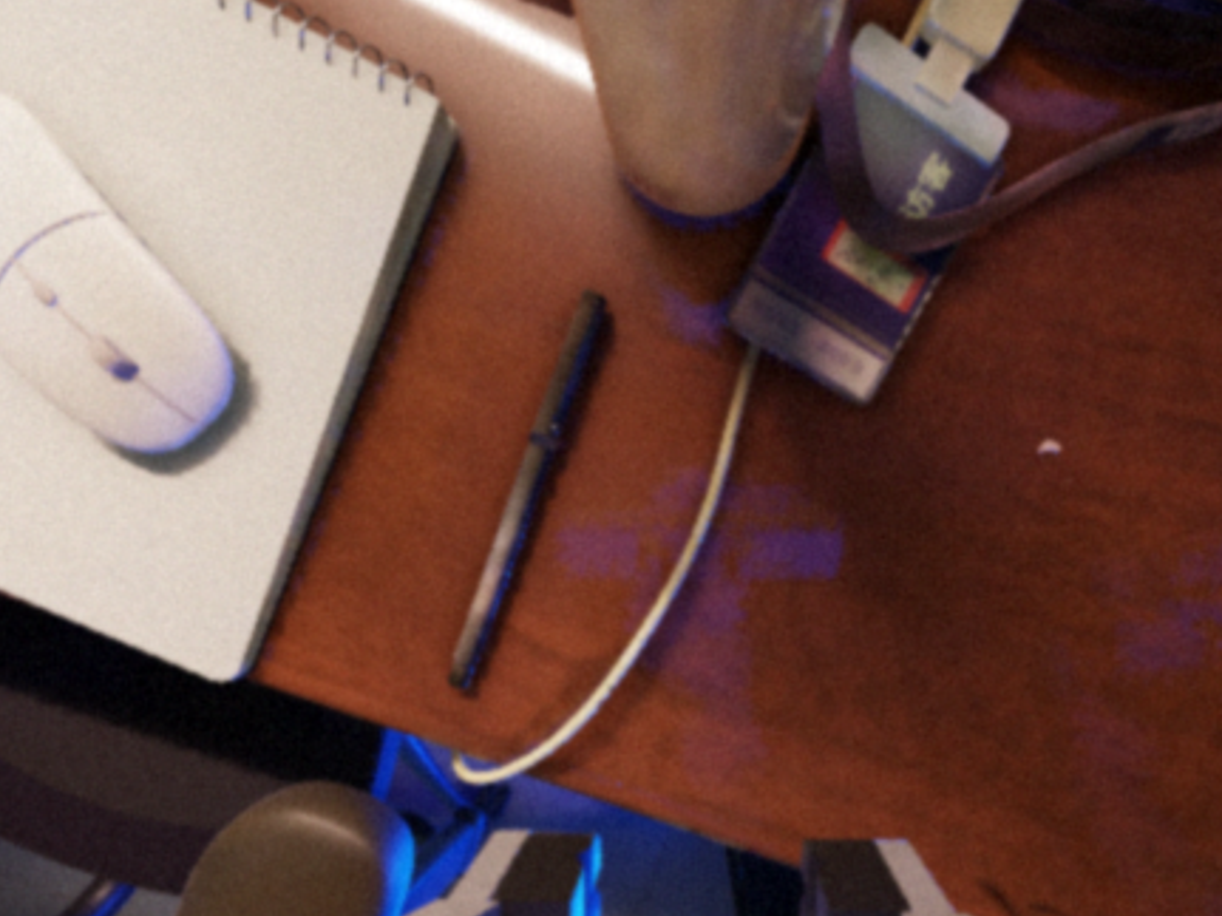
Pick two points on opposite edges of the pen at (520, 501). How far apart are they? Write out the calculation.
Actual span ≈ 14.6 cm
Edge pixels: (453, 685), (598, 293)
Span in the image = √((598 − 453)² + (685 − 293)²) = 418 px
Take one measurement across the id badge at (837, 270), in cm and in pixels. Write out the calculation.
Actual span ≈ 5.9 cm
Edge pixels: (768, 230), (918, 317)
Span in the image = √((918 − 768)² + (317 − 230)²) = 173 px
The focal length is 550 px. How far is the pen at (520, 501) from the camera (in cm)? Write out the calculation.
Distance = focal length × actual span ÷ span in the image = 550 × 14.6 ÷ 418 = 19.2 cm
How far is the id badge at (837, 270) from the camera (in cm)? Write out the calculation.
Distance = focal length × actual span ÷ span in the image = 550 × 5.9 ÷ 173 = 18.8 cm
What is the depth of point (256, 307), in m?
0.180
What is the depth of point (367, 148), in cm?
17.1
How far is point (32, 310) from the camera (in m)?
0.161
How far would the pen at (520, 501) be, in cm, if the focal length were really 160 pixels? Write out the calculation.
Distance = focal length × actual span ÷ span in the image = 160 × 14.6 ÷ 418 = 5.6 cm
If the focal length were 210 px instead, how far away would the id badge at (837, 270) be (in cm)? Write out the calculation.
Distance = focal length × actual span ÷ span in the image = 210 × 5.9 ÷ 173 = 7.2 cm
